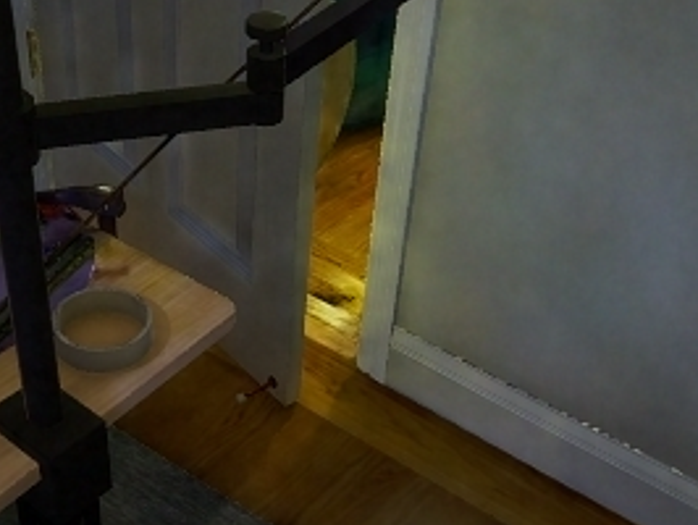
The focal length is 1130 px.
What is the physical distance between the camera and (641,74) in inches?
58.59

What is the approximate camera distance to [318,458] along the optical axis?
189.3cm

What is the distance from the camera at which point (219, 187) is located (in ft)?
6.124

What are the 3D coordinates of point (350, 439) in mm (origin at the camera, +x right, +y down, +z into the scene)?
(2, 305, 1933)

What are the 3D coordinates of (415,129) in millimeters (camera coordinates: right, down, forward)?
(100, -200, 1729)

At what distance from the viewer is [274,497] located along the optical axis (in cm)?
181.6

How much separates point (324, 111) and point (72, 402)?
1587 millimetres

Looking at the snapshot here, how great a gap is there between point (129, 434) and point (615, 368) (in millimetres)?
805

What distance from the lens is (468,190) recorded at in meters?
1.742

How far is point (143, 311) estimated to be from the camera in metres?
0.978

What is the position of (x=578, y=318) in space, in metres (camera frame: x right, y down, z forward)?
(0.347, 0.086, 1.732)

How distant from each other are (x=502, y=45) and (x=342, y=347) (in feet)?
2.419

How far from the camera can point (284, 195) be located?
1723mm

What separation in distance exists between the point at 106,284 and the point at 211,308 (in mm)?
102

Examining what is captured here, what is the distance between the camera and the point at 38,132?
71.5 centimetres

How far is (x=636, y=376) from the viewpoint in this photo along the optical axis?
1.719 meters

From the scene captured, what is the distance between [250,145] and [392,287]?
35.6 cm
